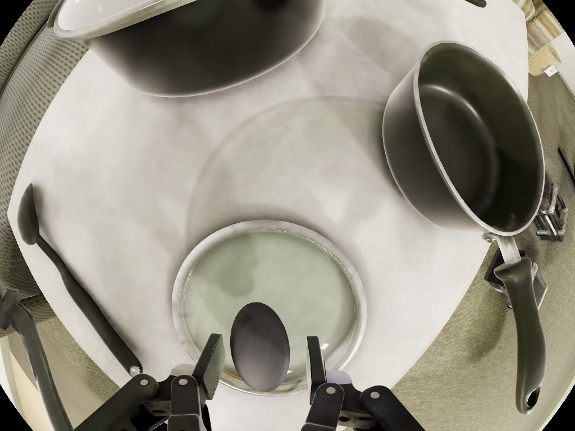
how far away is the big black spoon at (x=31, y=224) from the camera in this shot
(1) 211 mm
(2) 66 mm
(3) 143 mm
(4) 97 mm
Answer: 3
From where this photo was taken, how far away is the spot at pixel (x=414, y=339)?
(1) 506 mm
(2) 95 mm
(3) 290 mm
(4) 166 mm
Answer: 4
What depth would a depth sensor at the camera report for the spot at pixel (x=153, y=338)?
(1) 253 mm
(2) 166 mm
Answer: 2
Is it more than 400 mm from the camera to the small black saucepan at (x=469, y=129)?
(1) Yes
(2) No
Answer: 2
